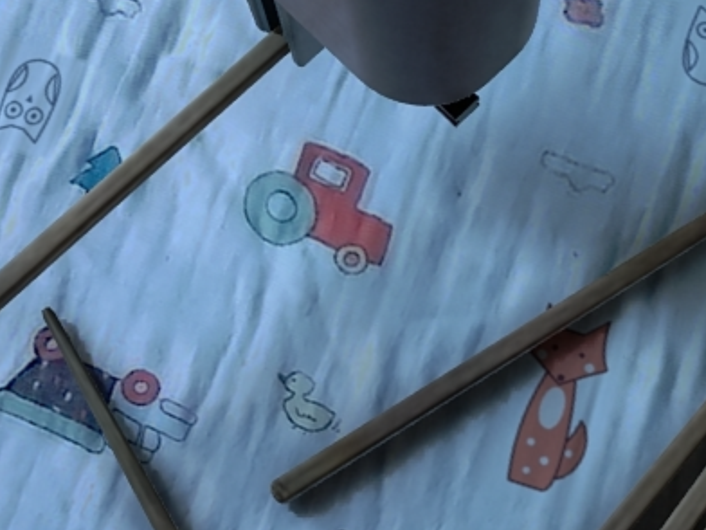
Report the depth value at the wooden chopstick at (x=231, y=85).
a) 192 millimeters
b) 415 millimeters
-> b) 415 millimeters
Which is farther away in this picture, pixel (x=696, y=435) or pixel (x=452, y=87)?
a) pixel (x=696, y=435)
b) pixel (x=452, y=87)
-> a) pixel (x=696, y=435)
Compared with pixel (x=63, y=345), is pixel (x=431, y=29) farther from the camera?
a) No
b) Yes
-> a) No
